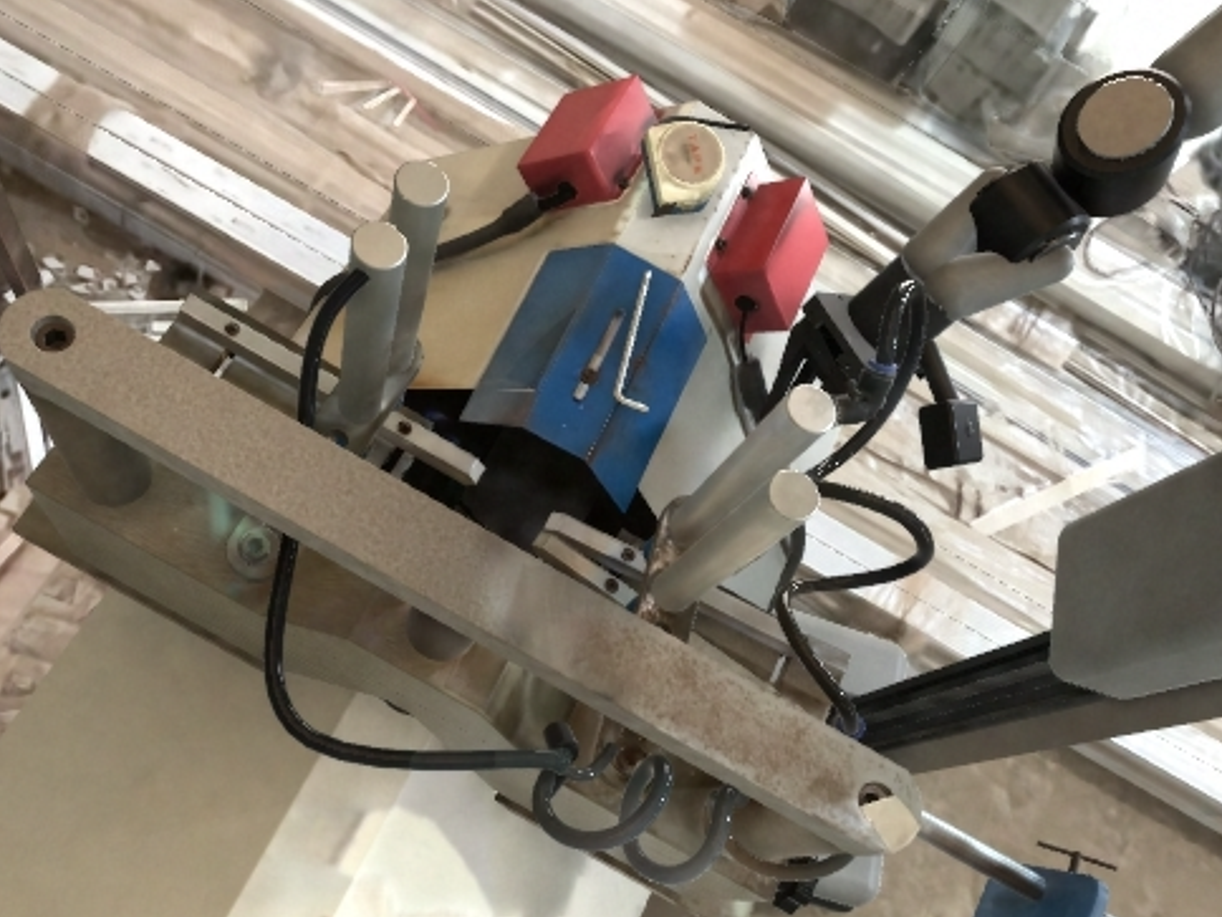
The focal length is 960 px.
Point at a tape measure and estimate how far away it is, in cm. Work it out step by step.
Position in the image: (675, 190)
Endpoints: (695, 116), (695, 212)
Size in pixels = 212 − 116 = 96 px
Actual size ≈ 7.2 cm
Distance from the camera = focal length × actual size ÷ size in pixels = 960 × 7.2 ÷ 96 = 72.0 cm
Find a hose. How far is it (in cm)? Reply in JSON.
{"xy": [445, 756], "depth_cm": 41.3}
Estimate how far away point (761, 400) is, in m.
0.852
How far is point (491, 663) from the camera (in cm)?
51.8
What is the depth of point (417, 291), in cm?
52.4
